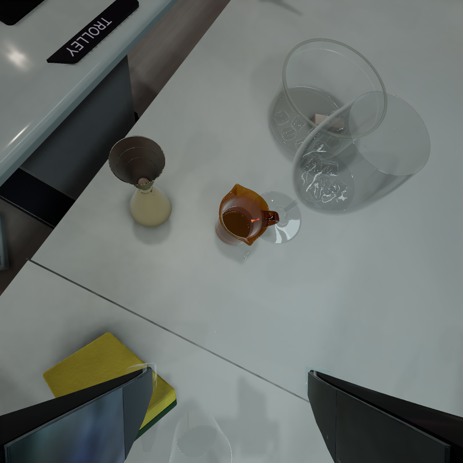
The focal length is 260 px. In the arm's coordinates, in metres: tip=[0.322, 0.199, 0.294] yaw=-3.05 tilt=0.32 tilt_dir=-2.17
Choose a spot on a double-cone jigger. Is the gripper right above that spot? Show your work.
Double-cone jigger: pixel (133, 160)
Going straight down, the gripper lands at: (199, 326)
Error right in the image ≈ -0.074 m
Error up in the image ≈ 0.156 m
Image right, in the arm's axes = (cos(yaw), sin(yaw)) = (cos(-3.05), sin(-3.05)) = (-0.996, -0.091)
Image up, in the arm's axes = (-sin(yaw), cos(yaw)) = (0.091, -0.996)
Move = error right × image right + error up × image up = -0.074 × (-0.996, -0.091) + 0.156 × (0.091, -0.996) = (0.088, -0.149) m
Goal = tip + move = (0.322, 0.199) + (0.088, -0.149) = (0.410, 0.050) m
Distance to move = √(0.088² + (-0.149)²) = 0.173 m
Lined up (within 0.02 m)? 0.173 ≥ 0.02, so no
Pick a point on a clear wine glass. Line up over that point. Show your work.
Clear wine glass: pixel (338, 159)
Going straight down, the gripper lands at: (199, 326)
Error right in the image ≈ 0.072 m
Error up in the image ≈ 0.126 m
Image right, in the arm's axes = (cos(yaw), sin(yaw)) = (cos(-3.05), sin(-3.05)) = (-0.996, -0.091)
Image up, in the arm's axes = (-sin(yaw), cos(yaw)) = (0.091, -0.996)
Move = error right × image right + error up × image up = 0.072 × (-0.996, -0.091) + 0.126 × (0.091, -0.996) = (-0.060, -0.132) m
Goal = tip + move = (0.322, 0.199) + (-0.060, -0.132) = (0.262, 0.067) m
Distance to move = √((-0.060)² + (-0.132)²) = 0.145 m
Already lined up (within 0.02 m)? 0.145 ≥ 0.02, so no
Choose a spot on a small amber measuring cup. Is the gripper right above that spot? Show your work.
Small amber measuring cup: pixel (233, 221)
Going straight down, the gripper lands at: (199, 326)
Error right in the image ≈ 0.039 m
Error up in the image ≈ 0.128 m
Image right, in the arm's axes = (cos(yaw), sin(yaw)) = (cos(-3.05), sin(-3.05)) = (-0.996, -0.091)
Image up, in the arm's axes = (-sin(yaw), cos(yaw)) = (0.091, -0.996)
Move = error right × image right + error up × image up = 0.039 × (-0.996, -0.091) + 0.128 × (0.091, -0.996) = (-0.027, -0.131) m
Goal = tip + move = (0.322, 0.199) + (-0.027, -0.131) = (0.295, 0.068) m
Distance to move = √((-0.027)² + (-0.131)²) = 0.134 m
Lined up (within 0.02 m)? 0.134 ≥ 0.02, so no
